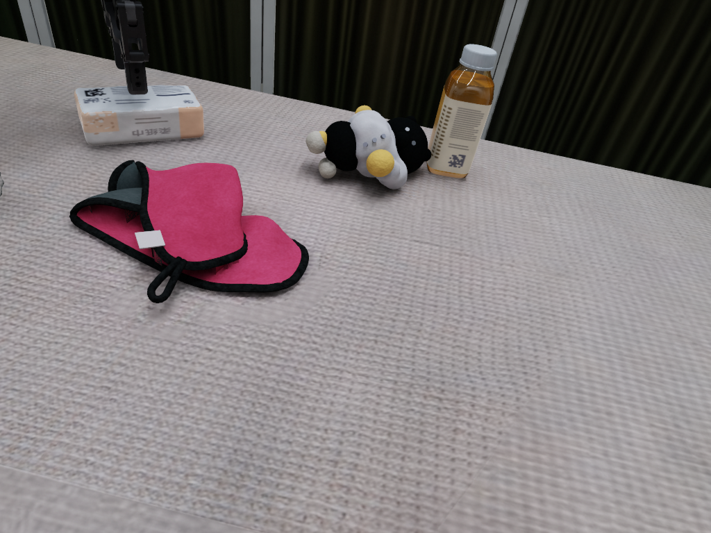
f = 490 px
the pink cloth at (139, 218) camera depth (inches):
19.3
camera depth of the surface at (684, 292) (inches):
21.7
depth of the surface at (677, 174) (inches):
39.1
the surface at (537, 189) distance from lens (inches):
27.3
